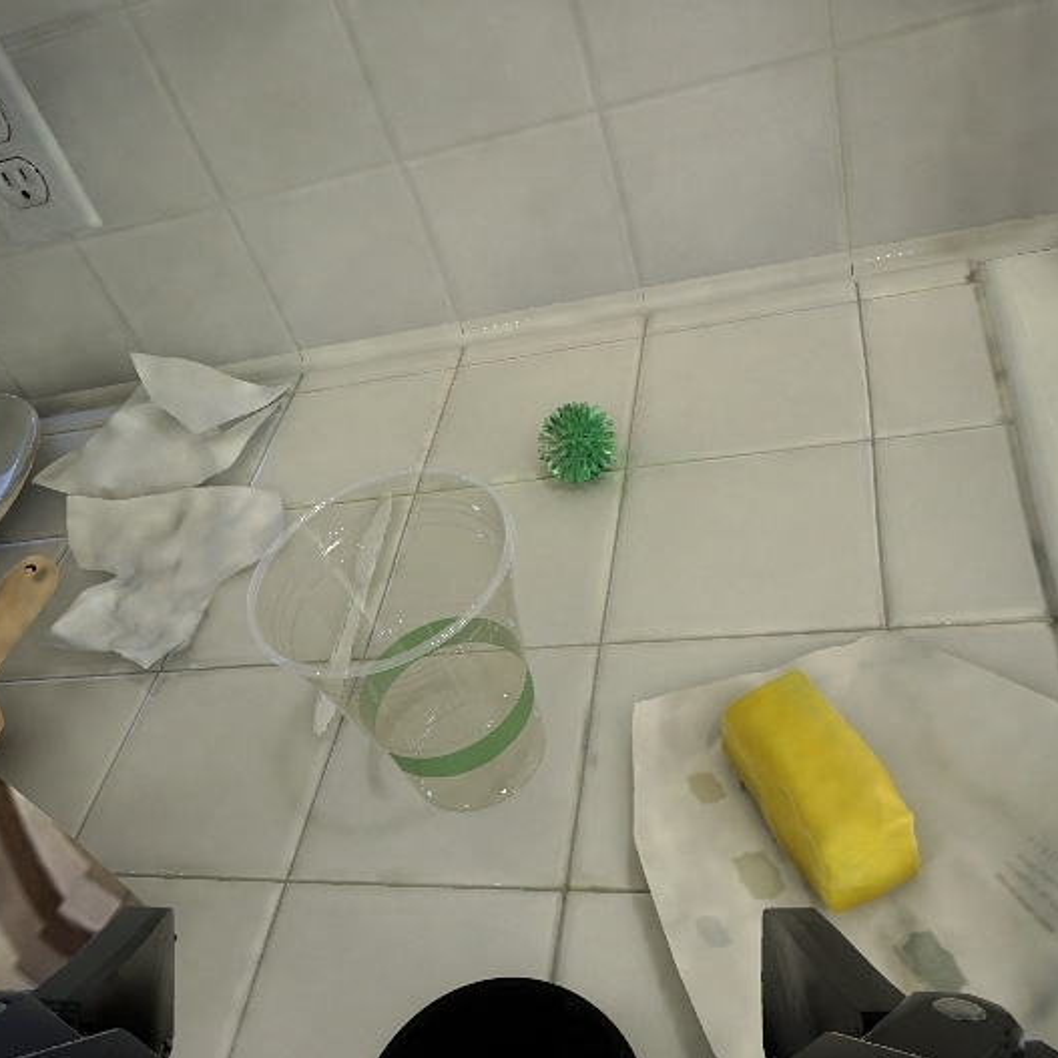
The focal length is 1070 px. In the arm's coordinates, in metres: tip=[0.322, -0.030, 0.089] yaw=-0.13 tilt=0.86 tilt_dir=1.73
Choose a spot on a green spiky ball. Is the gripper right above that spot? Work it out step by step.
Green spiky ball: at (575, 428)
Spot straight below the gripper: below the image
Offset right in the image ≈ 0.007 m
Offset up in the image ≈ 0.331 m
Image right, in the arm's axes = (cos(yaw), sin(yaw)) = (cos(-0.13), sin(-0.13)) = (0.992, -0.130)
Image up, in the arm's axes = (-sin(yaw), cos(yaw)) = (0.130, 0.992)
Move = offset right · image right + offset up · image up = 0.007 · (0.992, -0.130) + 0.331 · (0.130, 0.992) = (0.050, 0.327) m
Target = tip + move = (0.322, -0.030) + (0.050, 0.327) = (0.372, 0.297) m
Distance to move = √(0.050² + 0.327²) = 0.331 m
Lined up (within 0.02 m)? 0.331 ≥ 0.02, so no
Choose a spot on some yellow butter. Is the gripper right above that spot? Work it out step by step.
Yellow butter: at (800, 785)
Spot straight below the gripper: below the image
Offset right in the image ≈ 0.062 m
Offset up in the image ≈ 0.114 m
Image right, in the arm's axes = (cos(yaw), sin(yaw)) = (cos(-0.13), sin(-0.13)) = (0.992, -0.130)
Image up, in the arm's axes = (-sin(yaw), cos(yaw)) = (0.130, 0.992)
Move = offset right · image right + offset up · image up = 0.062 · (0.992, -0.130) + 0.114 · (0.130, 0.992) = (0.076, 0.105) m
Target = tip + move = (0.322, -0.030) + (0.076, 0.105) = (0.398, 0.075) m
Distance to move = √(0.076² + 0.105²) = 0.130 m
Lined up (within 0.02 m)? 0.130 ≥ 0.02, so no
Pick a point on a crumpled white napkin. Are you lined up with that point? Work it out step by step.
Crumpled white napkin: at (165, 607)
Spot straight below the gripper: below the image
Offset right in the image ≈ -0.217 m
Offset up in the image ≈ 0.305 m
Image right, in the arm's axes = (cos(yaw), sin(yaw)) = (cos(-0.13), sin(-0.13)) = (0.992, -0.130)
Image up, in the arm's axes = (-sin(yaw), cos(yaw)) = (0.130, 0.992)
Move = offset right · image right + offset up · image up = -0.217 · (0.992, -0.130) + 0.305 · (0.130, 0.992) = (-0.176, 0.331) m
Target = tip + move = (0.322, -0.030) + (-0.176, 0.331) = (0.146, 0.301) m
Distance to move = √((-0.176)² + 0.331²) = 0.375 m
Lined up (within 0.02 m)? 0.375 ≥ 0.02, so no
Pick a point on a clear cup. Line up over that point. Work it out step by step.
Clear cup: at (430, 577)
Spot straight below the gripper: below the image
Offset right in the image ≈ -0.050 m
Offset up in the image ≈ 0.213 m
Image right, in the arm's axes = (cos(yaw), sin(yaw)) = (cos(-0.13), sin(-0.13)) = (0.992, -0.130)
Image up, in the arm's axes = (-sin(yaw), cos(yaw)) = (0.130, 0.992)
Move = offset right · image right + offset up · image up = -0.050 · (0.992, -0.130) + 0.213 · (0.130, 0.992) = (-0.022, 0.218) m
Target = tip + move = (0.322, -0.030) + (-0.022, 0.218) = (0.300, 0.188) m
Distance to move = √((-0.022)² + 0.218²) = 0.219 m
Lined up before the move (within 0.02 m)? 0.219 ≥ 0.02, so no
